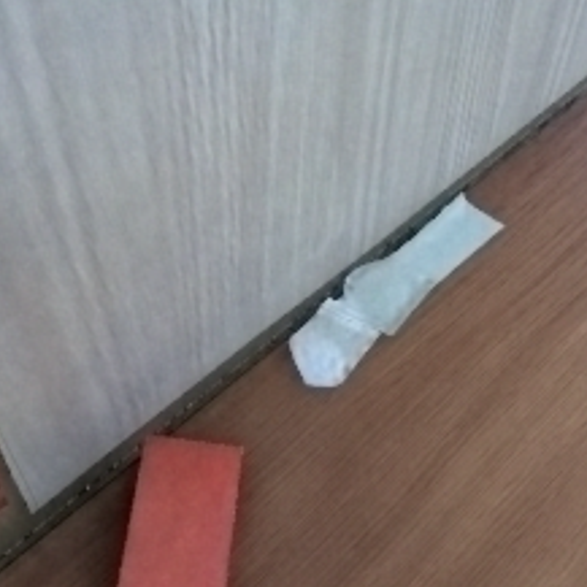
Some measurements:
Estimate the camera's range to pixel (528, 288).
0.292 m.
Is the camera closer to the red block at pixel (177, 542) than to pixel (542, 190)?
Yes.
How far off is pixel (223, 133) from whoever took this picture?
0.196 m.
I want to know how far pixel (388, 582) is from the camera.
0.224 m.
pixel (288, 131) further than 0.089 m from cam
Yes.
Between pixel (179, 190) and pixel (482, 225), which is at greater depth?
Pixel (482, 225).
